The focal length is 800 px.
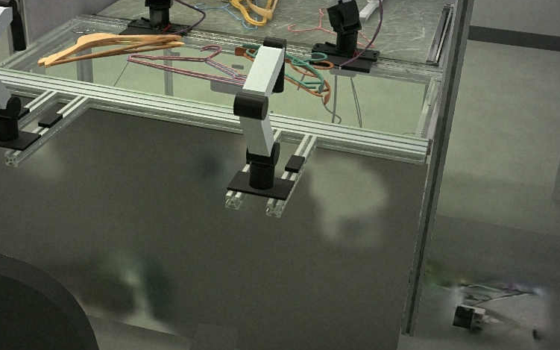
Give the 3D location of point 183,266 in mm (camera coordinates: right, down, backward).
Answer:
(-277, 262, -2294)

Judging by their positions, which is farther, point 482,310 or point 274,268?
point 482,310

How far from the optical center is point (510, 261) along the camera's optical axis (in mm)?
2848

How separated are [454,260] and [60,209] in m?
1.381

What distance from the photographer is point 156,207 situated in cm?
222.2

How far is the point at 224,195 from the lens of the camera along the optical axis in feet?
7.046

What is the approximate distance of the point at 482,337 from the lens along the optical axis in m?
2.479

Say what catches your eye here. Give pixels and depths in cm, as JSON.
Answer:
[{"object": "wooden hanger", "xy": [174, 44], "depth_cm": 240.6}, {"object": "mustard yellow hanger", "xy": [234, 0], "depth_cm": 280.5}, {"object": "wooden hangers", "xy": [57, 59], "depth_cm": 221.1}]

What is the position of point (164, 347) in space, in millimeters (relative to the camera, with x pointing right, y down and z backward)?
(-345, 513, -2376)

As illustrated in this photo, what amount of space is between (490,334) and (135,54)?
138.2 cm

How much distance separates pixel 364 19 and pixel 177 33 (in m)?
0.653

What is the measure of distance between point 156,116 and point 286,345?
0.785 metres

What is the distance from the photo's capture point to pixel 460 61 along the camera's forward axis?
80.07 inches

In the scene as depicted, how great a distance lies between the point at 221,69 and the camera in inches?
89.37

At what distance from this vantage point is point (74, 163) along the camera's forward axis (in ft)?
7.306

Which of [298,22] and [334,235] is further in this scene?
[298,22]

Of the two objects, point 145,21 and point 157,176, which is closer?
point 157,176

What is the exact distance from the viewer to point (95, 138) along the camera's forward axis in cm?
216.9
